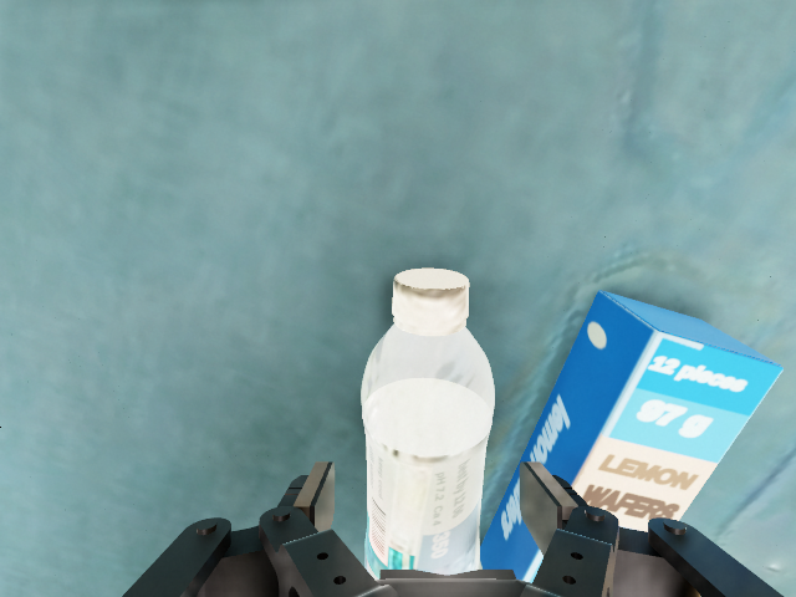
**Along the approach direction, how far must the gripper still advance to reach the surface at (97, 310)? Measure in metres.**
about 0.041 m

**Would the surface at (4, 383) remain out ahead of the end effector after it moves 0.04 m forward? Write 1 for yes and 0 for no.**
1

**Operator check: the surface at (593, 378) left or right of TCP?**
right

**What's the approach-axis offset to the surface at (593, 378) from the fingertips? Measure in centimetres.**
about 2.0 cm

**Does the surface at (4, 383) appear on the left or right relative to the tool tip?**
left

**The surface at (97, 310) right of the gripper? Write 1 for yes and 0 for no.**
0

